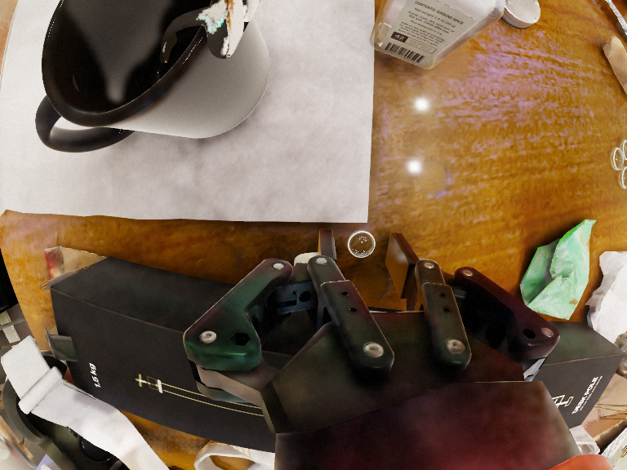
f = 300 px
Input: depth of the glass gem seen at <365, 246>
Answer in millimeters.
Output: about 176 mm
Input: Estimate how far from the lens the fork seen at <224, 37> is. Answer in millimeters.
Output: about 52 mm
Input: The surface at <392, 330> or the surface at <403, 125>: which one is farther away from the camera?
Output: the surface at <403, 125>
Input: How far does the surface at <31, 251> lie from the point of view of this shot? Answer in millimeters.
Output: about 189 mm
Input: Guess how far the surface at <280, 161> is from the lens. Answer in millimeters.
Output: about 166 mm
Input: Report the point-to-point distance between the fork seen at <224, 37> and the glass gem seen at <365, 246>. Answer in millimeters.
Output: about 143 mm
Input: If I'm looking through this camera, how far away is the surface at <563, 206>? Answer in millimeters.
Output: about 175 mm
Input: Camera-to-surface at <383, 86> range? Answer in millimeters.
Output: about 160 mm
